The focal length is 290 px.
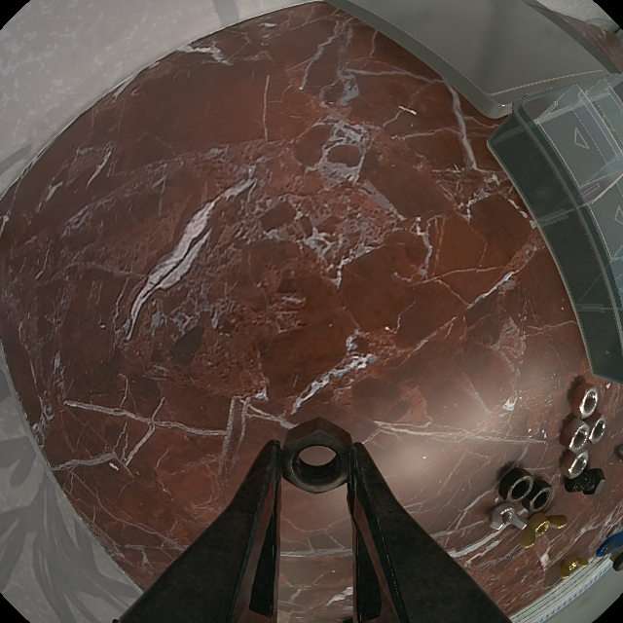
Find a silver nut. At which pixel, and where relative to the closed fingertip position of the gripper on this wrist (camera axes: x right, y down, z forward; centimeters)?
(595, 435), offset (23.1, 5.1, 4.5)

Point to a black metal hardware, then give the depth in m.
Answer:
(524, 478), 0.136 m

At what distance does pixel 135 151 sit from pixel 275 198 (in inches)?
4.50

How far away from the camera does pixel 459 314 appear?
5.93 inches

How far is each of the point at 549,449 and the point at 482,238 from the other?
0.167m

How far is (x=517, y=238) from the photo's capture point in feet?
0.488

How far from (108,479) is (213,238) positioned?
0.200m

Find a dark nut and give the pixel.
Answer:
(331, 433)

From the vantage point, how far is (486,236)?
0.149 m

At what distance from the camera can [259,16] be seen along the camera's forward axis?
0.150 meters

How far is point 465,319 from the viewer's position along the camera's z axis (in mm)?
150

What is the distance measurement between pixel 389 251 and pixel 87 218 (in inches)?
8.15

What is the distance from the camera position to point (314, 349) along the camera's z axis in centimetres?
15.3

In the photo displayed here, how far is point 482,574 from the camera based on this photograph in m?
0.151

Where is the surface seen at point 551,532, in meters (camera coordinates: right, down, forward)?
(0.230, 0.212, 0.148)

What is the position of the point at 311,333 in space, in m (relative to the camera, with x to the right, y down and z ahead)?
(0.000, 0.012, 0.153)

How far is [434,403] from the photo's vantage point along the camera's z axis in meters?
0.151
